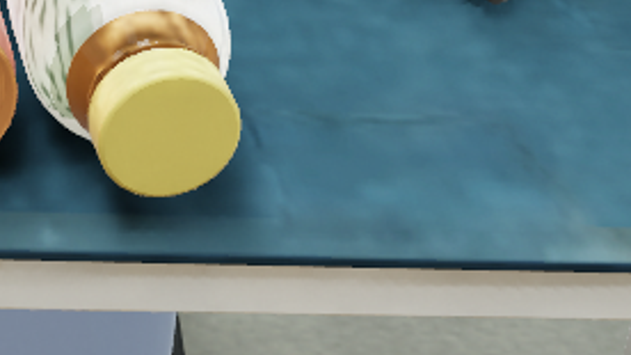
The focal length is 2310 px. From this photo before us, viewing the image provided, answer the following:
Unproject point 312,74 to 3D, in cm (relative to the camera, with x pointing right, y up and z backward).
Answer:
(-0.1, 3.4, -76.0)

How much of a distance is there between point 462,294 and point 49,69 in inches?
5.58

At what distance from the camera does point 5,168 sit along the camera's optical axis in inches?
27.23

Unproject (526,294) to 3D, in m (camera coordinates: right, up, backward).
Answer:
(0.064, -0.036, -0.703)

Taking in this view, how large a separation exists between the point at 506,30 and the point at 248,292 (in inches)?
6.53

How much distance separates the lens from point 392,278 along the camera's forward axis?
69.3 cm

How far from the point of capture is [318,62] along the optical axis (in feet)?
2.517

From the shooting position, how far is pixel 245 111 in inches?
28.98

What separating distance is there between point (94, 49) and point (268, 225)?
0.074 m

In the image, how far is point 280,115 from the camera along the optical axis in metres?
0.736

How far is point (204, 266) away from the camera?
2.233ft

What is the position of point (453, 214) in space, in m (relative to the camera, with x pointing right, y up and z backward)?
(0.042, -0.011, -0.702)

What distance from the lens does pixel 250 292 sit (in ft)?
2.258

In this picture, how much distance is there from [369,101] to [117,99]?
0.418 feet

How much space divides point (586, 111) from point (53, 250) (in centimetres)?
19.6

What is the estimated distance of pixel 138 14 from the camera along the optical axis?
2.190 feet

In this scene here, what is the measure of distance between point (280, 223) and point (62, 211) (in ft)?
0.212

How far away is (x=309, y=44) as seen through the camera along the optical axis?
2.547 feet
